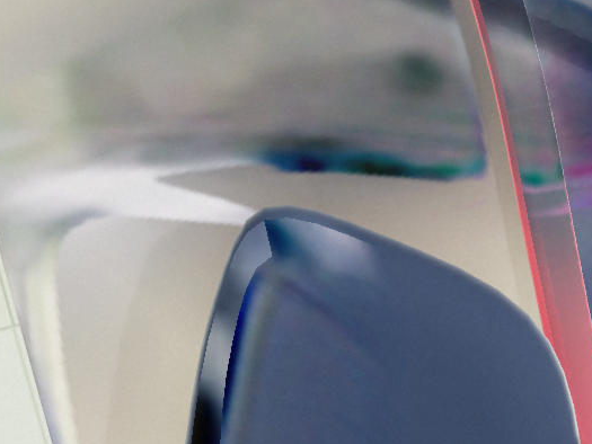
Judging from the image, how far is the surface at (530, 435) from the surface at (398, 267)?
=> 2.7 centimeters or so.
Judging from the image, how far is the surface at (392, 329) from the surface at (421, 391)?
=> 0.9 centimeters or so.
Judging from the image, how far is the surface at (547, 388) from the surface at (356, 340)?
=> 2.5 centimeters or so.
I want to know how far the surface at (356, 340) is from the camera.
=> Approximately 11.7 centimeters.
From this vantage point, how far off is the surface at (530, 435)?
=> Estimated at 11.7 centimeters.
